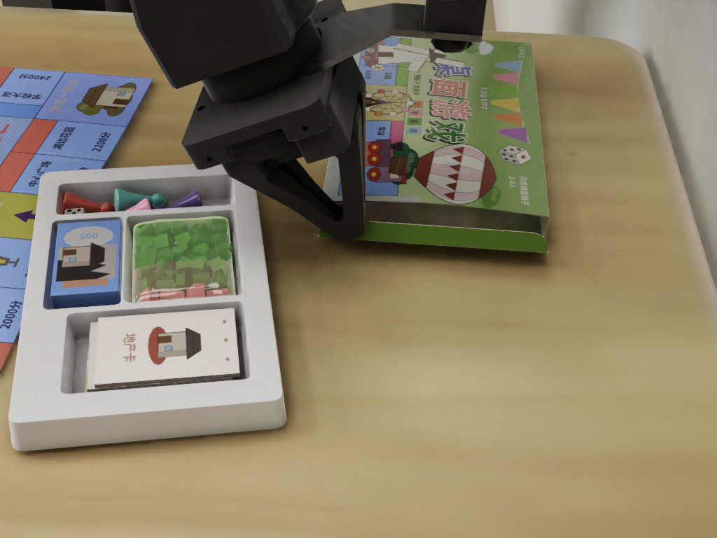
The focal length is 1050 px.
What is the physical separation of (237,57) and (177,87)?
0.030 metres

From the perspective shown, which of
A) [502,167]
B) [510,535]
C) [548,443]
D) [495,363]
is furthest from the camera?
[502,167]

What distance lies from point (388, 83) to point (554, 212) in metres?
0.133

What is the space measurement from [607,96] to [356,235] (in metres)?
0.238

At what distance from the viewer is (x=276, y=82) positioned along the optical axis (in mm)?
450

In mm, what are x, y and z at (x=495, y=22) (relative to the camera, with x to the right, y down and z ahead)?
(243, -438, 1865)

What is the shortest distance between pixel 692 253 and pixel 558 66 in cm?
20.2

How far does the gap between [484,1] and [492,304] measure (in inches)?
6.05

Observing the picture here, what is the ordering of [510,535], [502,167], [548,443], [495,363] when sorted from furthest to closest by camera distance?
[502,167], [495,363], [548,443], [510,535]

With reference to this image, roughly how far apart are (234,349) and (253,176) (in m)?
0.082

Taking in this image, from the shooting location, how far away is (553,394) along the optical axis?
472 millimetres

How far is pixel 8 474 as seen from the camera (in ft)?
1.411

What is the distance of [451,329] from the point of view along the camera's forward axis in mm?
503

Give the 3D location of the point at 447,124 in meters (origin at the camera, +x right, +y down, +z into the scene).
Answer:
(0.050, -0.082, 0.595)

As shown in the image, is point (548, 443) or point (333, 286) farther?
point (333, 286)

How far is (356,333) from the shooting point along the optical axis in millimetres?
499

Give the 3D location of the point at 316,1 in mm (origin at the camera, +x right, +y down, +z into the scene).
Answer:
(-18, -114, 450)

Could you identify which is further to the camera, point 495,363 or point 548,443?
point 495,363

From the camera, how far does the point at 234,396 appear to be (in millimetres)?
442

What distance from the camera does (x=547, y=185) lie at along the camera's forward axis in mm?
597

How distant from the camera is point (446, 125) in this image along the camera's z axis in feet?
1.947

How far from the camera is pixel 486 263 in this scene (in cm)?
54.2

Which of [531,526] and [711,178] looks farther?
[711,178]
